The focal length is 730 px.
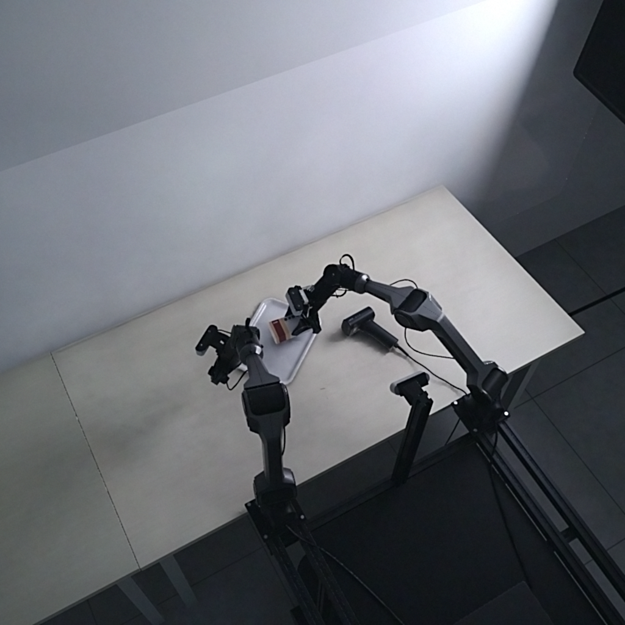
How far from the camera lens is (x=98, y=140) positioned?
1.651 metres

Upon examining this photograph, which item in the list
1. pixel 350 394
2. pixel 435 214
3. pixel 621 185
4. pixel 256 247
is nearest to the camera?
pixel 350 394

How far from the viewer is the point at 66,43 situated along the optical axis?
1437 millimetres

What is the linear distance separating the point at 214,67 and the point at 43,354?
3.270 ft

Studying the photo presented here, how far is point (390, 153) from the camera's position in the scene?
224.2cm

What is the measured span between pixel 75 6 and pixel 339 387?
118.4 cm

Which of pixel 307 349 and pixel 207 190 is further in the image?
pixel 307 349

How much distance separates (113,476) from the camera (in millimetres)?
1941

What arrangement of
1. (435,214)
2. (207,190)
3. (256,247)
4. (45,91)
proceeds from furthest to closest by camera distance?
1. (435,214)
2. (256,247)
3. (207,190)
4. (45,91)

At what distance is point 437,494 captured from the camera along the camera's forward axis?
6.343 ft

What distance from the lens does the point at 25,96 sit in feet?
4.853

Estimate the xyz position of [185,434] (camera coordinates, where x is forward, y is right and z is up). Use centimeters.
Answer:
(200.9, -34.6, -33.3)

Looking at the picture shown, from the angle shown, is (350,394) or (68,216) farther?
(350,394)

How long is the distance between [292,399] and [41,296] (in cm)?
73.1

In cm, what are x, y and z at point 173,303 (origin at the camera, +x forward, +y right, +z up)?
(224.4, -42.6, 2.9)

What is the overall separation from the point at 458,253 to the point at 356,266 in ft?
1.090

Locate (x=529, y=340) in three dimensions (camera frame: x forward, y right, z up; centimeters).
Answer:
(218.7, 64.6, -8.4)

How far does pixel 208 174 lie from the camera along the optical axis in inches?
75.32

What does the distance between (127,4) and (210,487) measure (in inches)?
46.19

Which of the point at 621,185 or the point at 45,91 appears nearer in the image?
the point at 45,91

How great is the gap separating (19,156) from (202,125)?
428 mm

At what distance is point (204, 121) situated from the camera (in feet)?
5.794

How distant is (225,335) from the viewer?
187.7cm
